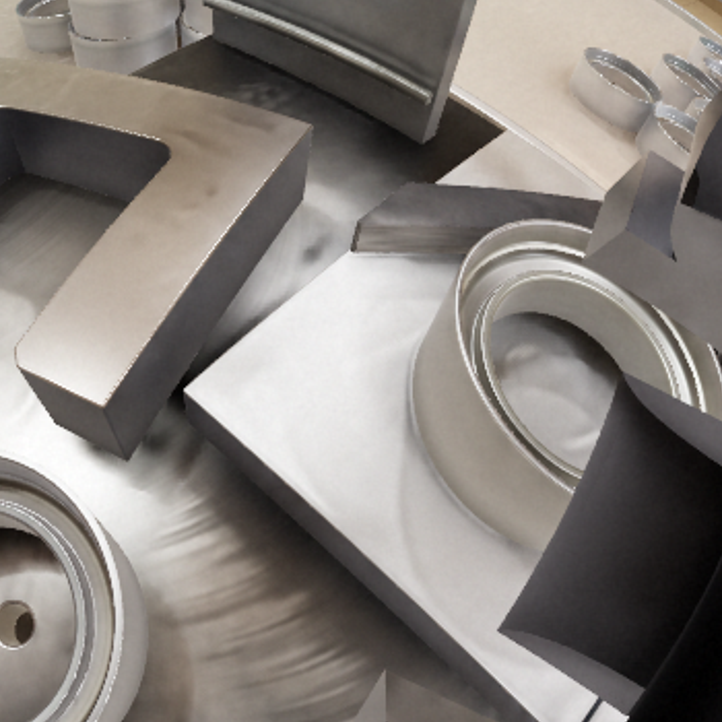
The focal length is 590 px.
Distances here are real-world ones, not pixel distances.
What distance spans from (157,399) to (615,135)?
0.416 metres

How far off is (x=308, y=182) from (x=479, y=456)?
11.9 cm

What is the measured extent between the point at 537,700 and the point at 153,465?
105 millimetres

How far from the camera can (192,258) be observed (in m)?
0.130

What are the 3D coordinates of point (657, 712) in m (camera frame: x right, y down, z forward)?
(0.009, 0.009, 0.014)

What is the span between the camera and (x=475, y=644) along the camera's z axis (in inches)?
4.41

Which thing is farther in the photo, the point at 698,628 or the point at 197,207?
the point at 197,207

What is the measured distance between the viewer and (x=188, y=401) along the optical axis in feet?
0.425

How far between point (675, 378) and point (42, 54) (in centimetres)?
43.7

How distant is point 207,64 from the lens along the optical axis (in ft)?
0.736

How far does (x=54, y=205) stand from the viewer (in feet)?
0.567

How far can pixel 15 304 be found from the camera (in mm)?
151

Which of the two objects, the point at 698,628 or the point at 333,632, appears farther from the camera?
the point at 333,632

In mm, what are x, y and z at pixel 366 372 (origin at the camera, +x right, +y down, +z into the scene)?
(1, 3, 139)

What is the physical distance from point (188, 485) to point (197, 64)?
0.594 feet

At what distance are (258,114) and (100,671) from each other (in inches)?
5.87

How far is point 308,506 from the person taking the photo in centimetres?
12.1

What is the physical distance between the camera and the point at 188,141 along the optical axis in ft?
0.496

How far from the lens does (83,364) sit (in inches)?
4.41

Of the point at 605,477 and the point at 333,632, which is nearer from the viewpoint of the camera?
the point at 605,477

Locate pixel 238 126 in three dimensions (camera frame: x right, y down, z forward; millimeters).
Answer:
(-31, -67, 157)
